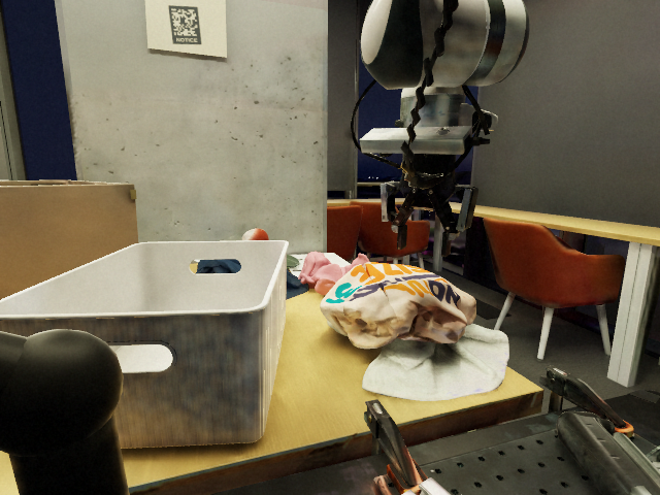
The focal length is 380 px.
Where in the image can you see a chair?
(551, 267)

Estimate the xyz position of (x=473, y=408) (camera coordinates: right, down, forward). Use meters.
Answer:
(0.187, 0.209, 0.490)

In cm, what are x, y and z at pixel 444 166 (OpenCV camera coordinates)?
(15.8, -11.1, 51.9)

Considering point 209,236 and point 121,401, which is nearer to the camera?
point 121,401

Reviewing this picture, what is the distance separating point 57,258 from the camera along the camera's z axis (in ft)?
2.603

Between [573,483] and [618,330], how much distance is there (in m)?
1.942

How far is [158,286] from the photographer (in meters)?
0.742

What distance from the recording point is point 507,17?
0.386 metres

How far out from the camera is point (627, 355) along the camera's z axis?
6.008 ft

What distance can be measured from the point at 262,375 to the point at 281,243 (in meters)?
0.362

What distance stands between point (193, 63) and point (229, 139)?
0.234 metres

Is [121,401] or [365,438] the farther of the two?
[365,438]

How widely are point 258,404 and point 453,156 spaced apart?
404 mm

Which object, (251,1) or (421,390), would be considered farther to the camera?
(251,1)

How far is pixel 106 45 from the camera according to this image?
3.410ft

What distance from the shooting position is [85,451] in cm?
10.9

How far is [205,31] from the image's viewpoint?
1.104m

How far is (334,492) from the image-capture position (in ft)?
1.164
